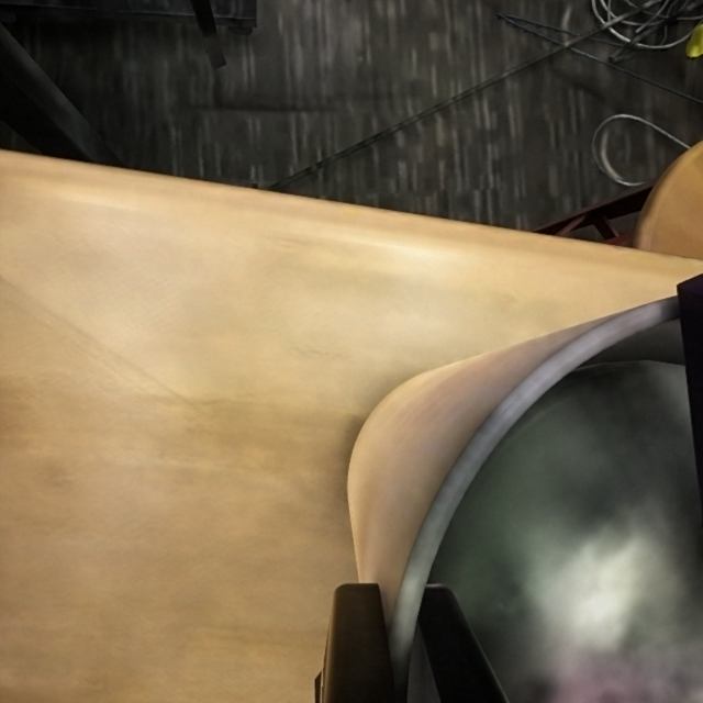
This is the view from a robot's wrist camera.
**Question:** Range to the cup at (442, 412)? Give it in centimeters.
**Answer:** 8.4 centimeters

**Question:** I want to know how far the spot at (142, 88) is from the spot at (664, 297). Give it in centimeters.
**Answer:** 126.2 centimeters

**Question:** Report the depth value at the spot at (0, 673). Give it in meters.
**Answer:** 0.172 meters

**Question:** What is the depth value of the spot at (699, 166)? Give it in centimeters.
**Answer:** 54.8 centimeters

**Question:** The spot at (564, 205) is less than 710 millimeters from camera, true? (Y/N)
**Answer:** N

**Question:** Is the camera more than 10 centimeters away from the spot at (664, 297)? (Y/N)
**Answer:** Y

